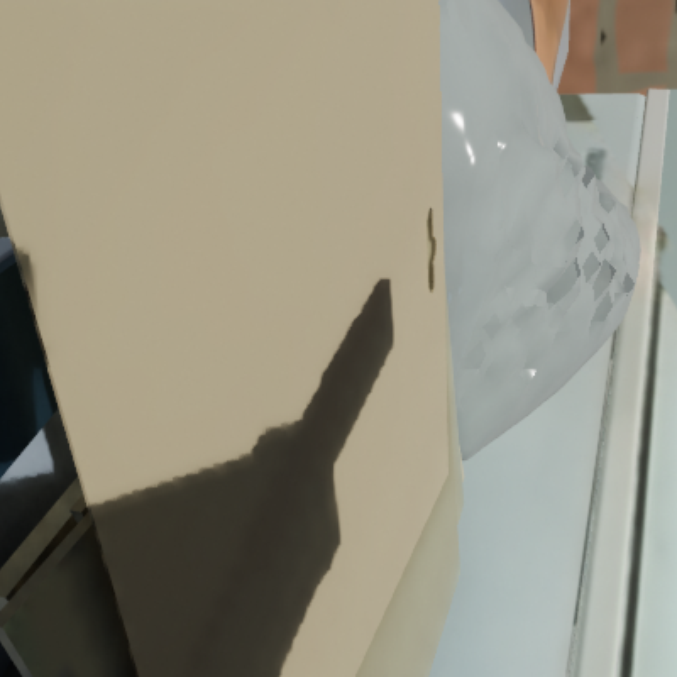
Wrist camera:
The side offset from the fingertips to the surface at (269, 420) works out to 27 mm to the left.
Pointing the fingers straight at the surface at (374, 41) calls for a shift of 8 mm to the left and 26 mm up.
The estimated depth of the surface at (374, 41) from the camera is 164 mm.
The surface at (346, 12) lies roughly 80 mm from the fingertips.
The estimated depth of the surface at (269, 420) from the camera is 134 mm.
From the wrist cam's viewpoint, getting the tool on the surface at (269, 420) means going down.
